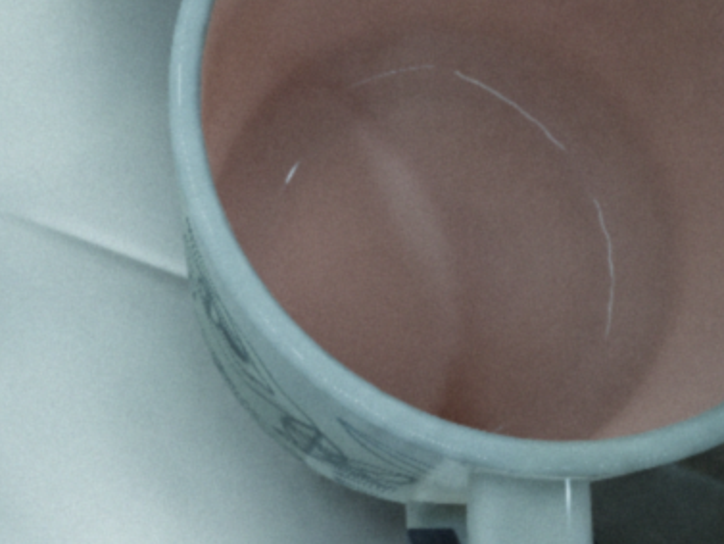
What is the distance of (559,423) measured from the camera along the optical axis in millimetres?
225

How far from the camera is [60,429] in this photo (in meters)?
0.242

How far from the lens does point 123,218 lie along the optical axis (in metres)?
0.248

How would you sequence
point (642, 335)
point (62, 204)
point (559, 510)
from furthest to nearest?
1. point (62, 204)
2. point (642, 335)
3. point (559, 510)

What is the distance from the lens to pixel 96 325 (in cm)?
24.5

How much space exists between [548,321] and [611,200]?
1.14 inches

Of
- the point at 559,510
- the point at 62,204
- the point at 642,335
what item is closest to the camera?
the point at 559,510

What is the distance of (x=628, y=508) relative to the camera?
246 mm

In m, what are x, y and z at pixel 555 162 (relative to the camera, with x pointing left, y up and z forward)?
(-0.041, 0.023, 0.243)

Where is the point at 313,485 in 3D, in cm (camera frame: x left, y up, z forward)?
(1.0, -4.6, 24.3)

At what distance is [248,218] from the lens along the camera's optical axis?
0.232 meters

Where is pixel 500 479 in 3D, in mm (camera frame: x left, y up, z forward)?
(-17, -26, 143)

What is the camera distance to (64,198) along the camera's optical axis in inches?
9.77

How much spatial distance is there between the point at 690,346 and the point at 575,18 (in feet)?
0.218

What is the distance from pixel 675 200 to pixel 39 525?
14.8 centimetres

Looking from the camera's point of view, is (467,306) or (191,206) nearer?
(191,206)

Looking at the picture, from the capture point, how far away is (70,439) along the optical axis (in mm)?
242

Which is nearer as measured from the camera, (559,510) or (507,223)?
(559,510)

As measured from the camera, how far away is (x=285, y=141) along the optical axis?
23.7cm

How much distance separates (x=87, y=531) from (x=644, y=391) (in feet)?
0.390

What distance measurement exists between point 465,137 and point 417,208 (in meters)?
0.019

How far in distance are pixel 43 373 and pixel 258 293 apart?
119mm
